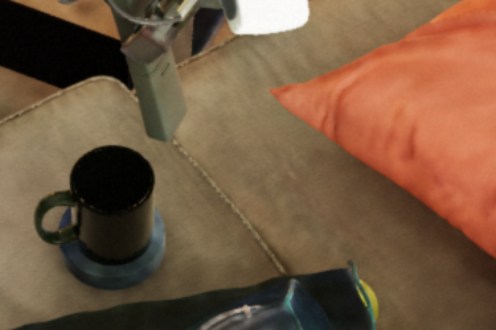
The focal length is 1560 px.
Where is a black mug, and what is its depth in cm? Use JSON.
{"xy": [113, 178], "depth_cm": 157.8}
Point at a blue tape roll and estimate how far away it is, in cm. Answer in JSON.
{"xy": [80, 264], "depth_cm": 156.8}
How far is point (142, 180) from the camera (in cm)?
155.6
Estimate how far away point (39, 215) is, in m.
1.52
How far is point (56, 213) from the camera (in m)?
1.64
